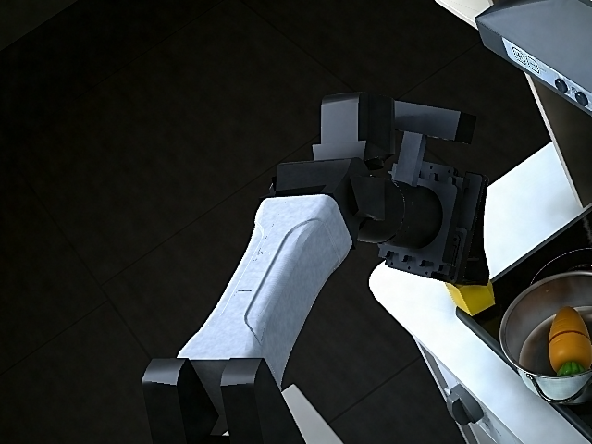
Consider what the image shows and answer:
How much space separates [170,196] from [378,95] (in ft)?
4.853

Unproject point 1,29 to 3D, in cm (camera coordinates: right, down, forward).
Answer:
(-64.3, -42.1, 303.4)

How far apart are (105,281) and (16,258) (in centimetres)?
25.0

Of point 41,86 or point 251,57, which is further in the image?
point 41,86

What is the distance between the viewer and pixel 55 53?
3.110 m

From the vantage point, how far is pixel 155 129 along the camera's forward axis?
279.1 centimetres

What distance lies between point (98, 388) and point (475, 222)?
1201 millimetres

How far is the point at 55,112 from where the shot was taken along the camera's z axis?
9.794 feet

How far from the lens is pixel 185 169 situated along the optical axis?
2.658m

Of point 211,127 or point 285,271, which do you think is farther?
point 211,127

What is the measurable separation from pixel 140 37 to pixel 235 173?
620 mm

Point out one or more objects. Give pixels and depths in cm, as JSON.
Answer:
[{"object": "orange toy food", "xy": [563, 321], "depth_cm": 124.1}]

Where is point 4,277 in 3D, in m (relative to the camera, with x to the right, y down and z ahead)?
(-0.553, 0.106, 2.636)

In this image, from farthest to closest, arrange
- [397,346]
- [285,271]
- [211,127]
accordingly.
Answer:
[211,127], [397,346], [285,271]

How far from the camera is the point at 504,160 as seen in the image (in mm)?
2331

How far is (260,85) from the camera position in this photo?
9.058ft

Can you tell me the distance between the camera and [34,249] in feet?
8.738

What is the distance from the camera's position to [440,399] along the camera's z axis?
2022 millimetres
